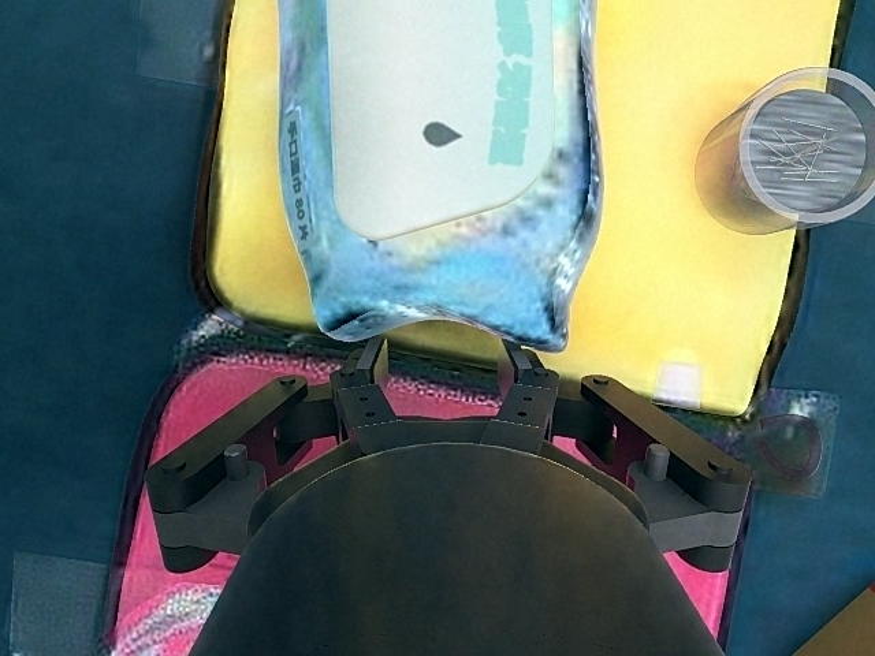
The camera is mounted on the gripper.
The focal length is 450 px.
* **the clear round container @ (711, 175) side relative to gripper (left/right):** right
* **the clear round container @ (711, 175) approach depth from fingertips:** 1.3 in
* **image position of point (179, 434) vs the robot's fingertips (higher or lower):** lower
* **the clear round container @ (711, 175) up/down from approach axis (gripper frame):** up 3.0 in
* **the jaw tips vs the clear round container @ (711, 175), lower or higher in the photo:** lower
